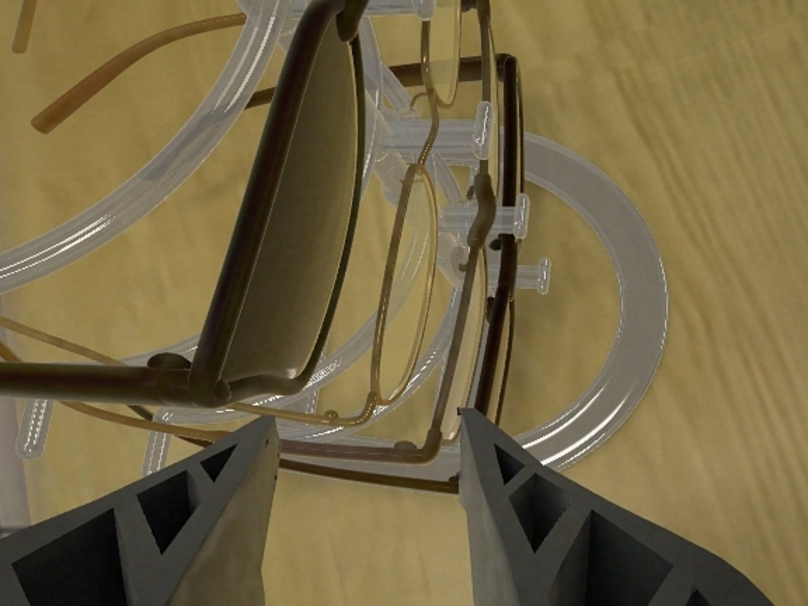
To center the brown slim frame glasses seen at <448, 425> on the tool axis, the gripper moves 1.4 cm to the right and 7.0 cm down.
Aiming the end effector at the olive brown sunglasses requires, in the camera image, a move up.
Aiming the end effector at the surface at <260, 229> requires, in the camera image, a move up.
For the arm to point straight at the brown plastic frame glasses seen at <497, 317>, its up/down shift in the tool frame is 6.1 cm down.
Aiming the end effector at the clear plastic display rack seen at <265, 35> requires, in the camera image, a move up.
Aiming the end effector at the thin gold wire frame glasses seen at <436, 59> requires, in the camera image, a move up.
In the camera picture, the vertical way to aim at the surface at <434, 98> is up.
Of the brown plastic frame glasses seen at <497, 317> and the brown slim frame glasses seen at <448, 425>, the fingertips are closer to the brown slim frame glasses.
